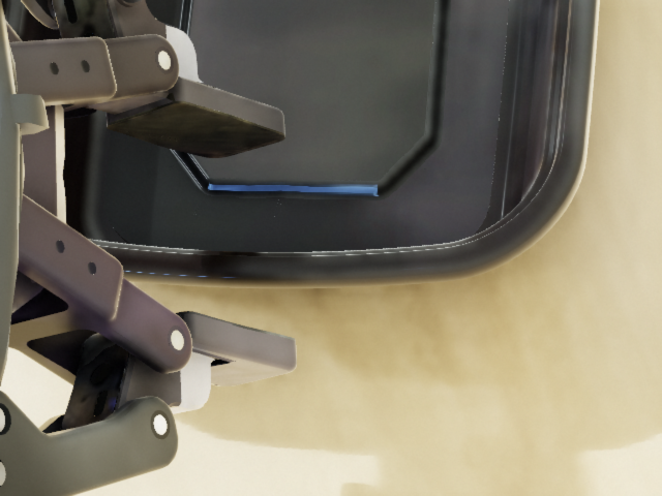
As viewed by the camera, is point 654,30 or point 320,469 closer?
point 320,469

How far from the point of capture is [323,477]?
1.718ft

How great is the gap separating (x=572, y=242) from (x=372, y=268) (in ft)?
0.220

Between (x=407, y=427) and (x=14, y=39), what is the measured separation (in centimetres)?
14.2

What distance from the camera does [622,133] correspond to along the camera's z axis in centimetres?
55.4

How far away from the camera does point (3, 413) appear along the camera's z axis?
1.357 feet

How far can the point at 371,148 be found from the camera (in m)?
0.556

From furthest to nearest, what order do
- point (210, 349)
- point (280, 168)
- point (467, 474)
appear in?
point (280, 168)
point (467, 474)
point (210, 349)

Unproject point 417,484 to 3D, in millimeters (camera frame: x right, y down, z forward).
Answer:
(20, 54, 520)

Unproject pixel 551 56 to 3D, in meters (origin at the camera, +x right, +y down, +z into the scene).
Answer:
(0.051, -0.044, 0.526)

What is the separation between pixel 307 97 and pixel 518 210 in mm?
82

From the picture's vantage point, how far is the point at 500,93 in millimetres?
562

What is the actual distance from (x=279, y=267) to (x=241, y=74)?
0.281ft

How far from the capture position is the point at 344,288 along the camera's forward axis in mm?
545

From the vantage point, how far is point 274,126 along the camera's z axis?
50.2 centimetres

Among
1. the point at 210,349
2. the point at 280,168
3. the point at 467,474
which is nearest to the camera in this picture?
the point at 210,349

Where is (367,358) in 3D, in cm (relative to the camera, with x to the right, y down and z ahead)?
(0.9, 2.6, 53.6)

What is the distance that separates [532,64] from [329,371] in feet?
0.302

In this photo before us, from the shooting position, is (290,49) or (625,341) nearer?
(625,341)

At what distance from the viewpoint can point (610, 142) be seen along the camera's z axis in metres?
0.554

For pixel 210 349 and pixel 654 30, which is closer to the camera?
pixel 210 349

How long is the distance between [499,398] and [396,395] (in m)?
0.024

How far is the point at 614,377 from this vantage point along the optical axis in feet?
1.725
